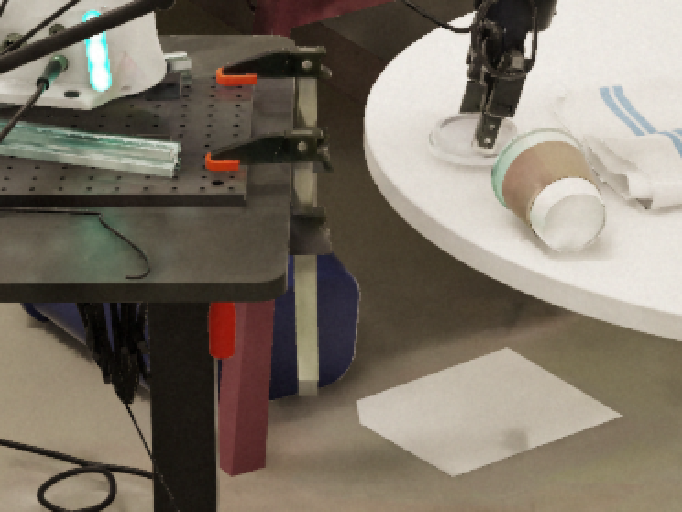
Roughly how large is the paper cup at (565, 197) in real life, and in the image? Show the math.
Real span ≈ 11.5 cm
Edge pixels: (509, 141), (601, 232)
Span in pixels = sqrt((601 - 509)^2 + (232 - 141)^2) = 129 px
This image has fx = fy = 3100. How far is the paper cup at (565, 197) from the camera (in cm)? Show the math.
Distance from the camera = focal length * real span / span in pixels = 3100 * 11.5 / 129 = 276.4 cm
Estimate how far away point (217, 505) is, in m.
3.028
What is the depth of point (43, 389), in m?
4.075
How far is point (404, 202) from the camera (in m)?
2.793
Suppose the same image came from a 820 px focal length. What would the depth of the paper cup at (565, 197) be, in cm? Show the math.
Distance from the camera = focal length * real span / span in pixels = 820 * 11.5 / 129 = 73.1 cm
